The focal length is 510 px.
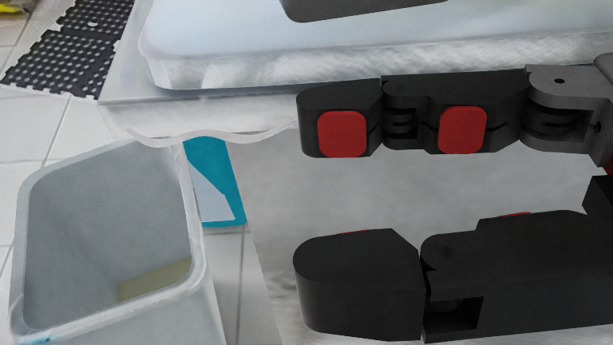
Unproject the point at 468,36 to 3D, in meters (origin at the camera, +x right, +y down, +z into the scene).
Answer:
(0.104, -0.088, 0.329)

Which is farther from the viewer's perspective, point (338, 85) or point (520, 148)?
point (520, 148)

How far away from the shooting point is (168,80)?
1.152ft

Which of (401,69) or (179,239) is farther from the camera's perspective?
(179,239)

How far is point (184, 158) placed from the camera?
0.86 m

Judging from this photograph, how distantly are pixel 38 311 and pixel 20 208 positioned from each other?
17.7 centimetres

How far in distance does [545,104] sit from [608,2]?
10.2 centimetres

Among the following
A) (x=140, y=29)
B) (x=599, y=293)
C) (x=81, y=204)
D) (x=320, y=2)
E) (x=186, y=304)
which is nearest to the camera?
(x=599, y=293)

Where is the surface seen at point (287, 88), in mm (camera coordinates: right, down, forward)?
(-13, -59, 360)

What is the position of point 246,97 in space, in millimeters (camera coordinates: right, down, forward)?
(-43, -53, 361)

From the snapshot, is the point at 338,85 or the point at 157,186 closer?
the point at 338,85

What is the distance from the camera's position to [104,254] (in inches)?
41.19

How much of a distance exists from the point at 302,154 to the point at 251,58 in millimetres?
138

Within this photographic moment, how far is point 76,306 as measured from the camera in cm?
88.3

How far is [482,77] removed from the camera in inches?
12.48

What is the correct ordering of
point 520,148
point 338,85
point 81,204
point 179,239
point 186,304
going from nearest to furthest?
point 338,85
point 520,148
point 186,304
point 81,204
point 179,239

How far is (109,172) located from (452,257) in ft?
2.69

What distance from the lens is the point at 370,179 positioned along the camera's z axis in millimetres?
486

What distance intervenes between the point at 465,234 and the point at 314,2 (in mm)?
128

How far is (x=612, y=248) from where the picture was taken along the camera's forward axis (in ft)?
0.69

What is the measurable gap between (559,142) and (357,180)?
8.04 inches

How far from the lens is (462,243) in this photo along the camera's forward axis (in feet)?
0.71

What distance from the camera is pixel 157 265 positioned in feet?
3.72
